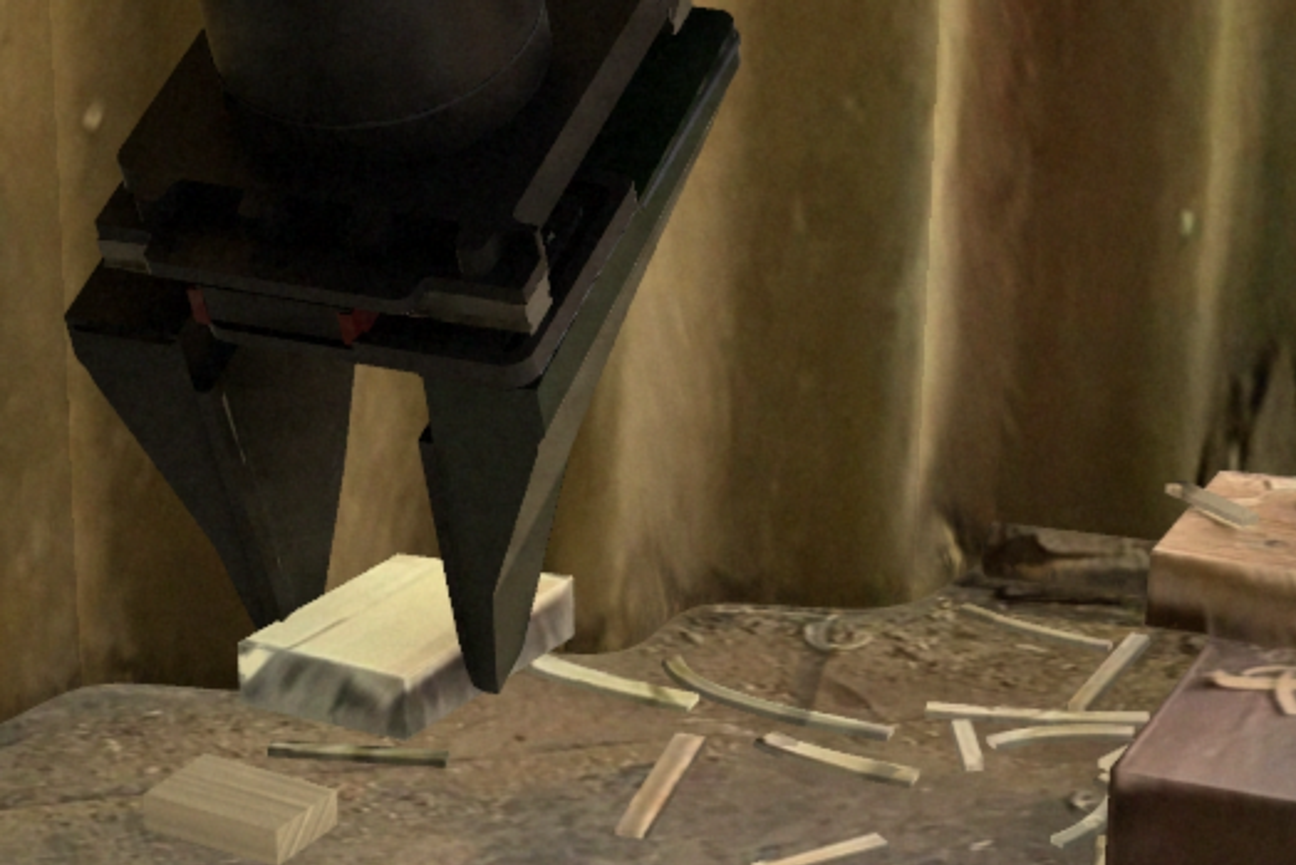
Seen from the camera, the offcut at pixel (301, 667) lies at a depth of 970 mm.
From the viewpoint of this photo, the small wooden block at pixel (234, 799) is 1233 mm away.
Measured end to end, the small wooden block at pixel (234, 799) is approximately 39 mm.
